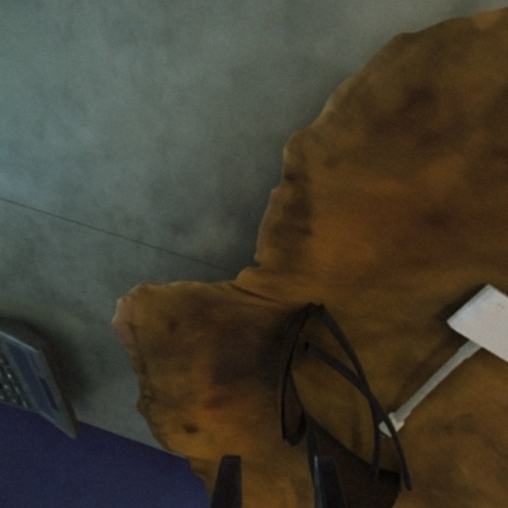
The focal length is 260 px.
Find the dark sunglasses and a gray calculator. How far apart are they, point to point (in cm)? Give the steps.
Dark sunglasses: pixel (358, 485), depth ~ 15.8 cm
Gray calculator: pixel (0, 376), depth ~ 22.4 cm
Offset in the image plane ~ 28.7 cm
Depth offset = 22.4 - 15.8 = 6.6 cm
Straight-line distance = sqrt(offset in the image plane**2 + depth offset**2) = sqrt(28.7**2 + 6.6**2) = 29.4 cm
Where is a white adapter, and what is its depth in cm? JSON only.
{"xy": [506, 319], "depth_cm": 12.2}
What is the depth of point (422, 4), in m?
0.10
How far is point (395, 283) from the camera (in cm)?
13.2
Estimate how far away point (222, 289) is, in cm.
11.3
